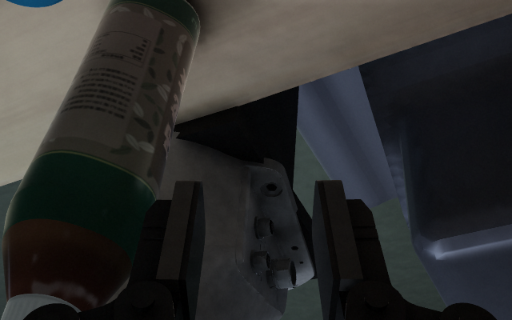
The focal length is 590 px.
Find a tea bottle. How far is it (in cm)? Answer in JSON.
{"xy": [150, 59], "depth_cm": 29.9}
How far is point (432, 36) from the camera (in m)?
0.357
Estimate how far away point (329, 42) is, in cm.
36.6
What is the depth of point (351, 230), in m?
0.141
